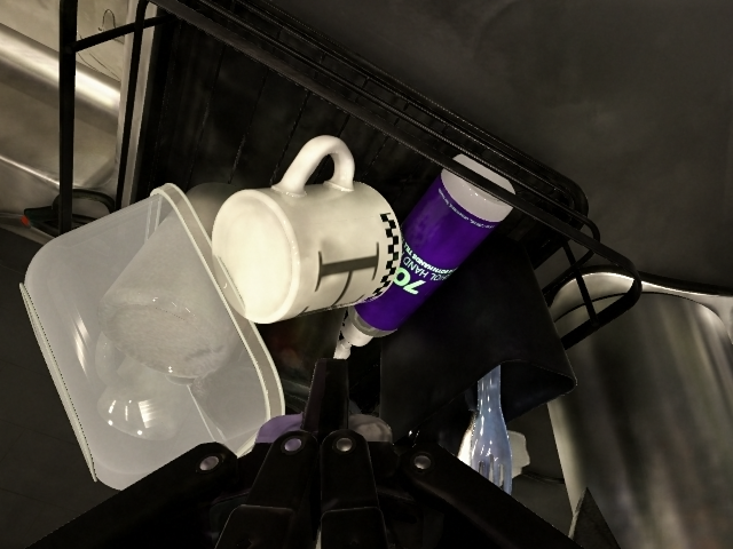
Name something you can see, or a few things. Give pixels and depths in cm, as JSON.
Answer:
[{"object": "white mug", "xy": [285, 233], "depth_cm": 22.6}, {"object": "black dish rack", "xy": [566, 229], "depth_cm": 22.3}, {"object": "utensils", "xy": [490, 415], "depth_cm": 30.2}]

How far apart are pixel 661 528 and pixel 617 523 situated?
0.025 metres

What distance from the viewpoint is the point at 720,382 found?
1.037 ft

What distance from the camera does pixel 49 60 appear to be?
475 millimetres

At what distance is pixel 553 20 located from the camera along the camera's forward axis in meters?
0.269

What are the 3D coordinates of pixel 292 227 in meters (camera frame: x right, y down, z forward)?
(-0.036, -0.023, 0.226)

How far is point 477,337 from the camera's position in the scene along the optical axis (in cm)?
26.6

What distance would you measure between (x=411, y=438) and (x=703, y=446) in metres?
0.183

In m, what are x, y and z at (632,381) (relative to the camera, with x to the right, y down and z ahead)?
(0.190, 0.076, 0.326)

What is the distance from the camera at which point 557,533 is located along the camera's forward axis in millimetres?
87

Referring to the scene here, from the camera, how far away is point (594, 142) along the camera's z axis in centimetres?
31.5

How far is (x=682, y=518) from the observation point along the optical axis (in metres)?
0.264

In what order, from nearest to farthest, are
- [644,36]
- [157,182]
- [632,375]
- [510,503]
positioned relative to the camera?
[510,503] < [644,36] < [632,375] < [157,182]

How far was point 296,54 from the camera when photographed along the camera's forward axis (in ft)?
0.739

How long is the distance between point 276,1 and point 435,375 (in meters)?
0.257

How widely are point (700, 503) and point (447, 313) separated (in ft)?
0.592

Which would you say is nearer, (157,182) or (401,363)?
(401,363)

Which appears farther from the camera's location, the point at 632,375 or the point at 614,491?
the point at 632,375
